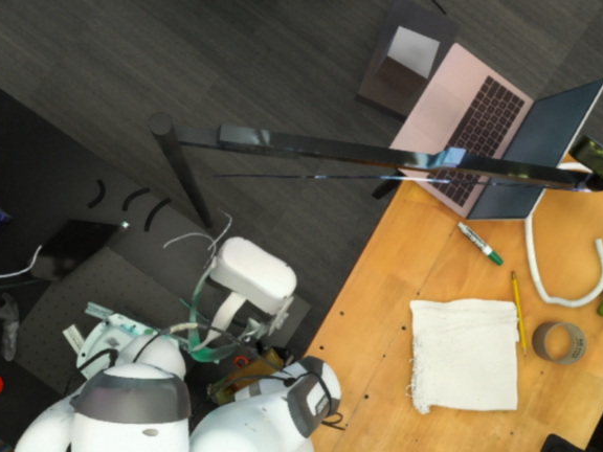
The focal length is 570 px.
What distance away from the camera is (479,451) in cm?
118.3

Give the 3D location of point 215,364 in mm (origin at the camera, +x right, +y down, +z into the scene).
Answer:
(-189, 303, 1237)

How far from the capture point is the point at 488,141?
4.082ft

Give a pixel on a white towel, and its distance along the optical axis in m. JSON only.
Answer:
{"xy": [474, 368], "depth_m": 1.190}

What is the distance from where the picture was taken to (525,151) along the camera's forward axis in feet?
3.830

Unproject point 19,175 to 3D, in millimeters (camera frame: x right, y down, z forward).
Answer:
(-633, -114, 1248)

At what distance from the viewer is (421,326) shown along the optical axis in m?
1.192

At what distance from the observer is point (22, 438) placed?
1.867ft

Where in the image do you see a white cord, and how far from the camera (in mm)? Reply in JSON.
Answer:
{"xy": [570, 304], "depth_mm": 1223}

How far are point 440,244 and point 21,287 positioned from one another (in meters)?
0.912

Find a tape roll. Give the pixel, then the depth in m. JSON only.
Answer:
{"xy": [574, 355], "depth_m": 1.198}

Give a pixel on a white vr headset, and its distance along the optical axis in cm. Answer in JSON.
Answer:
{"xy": [251, 284], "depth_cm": 106.6}

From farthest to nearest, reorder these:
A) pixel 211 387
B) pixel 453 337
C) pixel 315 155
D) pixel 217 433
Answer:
pixel 453 337 > pixel 211 387 > pixel 315 155 > pixel 217 433

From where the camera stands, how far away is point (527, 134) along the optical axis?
1.201 m

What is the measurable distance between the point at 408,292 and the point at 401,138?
1.071 feet

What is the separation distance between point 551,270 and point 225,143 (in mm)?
777

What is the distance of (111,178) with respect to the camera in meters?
1.269

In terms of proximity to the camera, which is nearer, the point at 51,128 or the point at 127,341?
the point at 127,341

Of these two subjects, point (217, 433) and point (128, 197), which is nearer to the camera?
point (217, 433)

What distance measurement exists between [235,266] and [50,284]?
461mm

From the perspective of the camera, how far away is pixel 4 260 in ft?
4.018
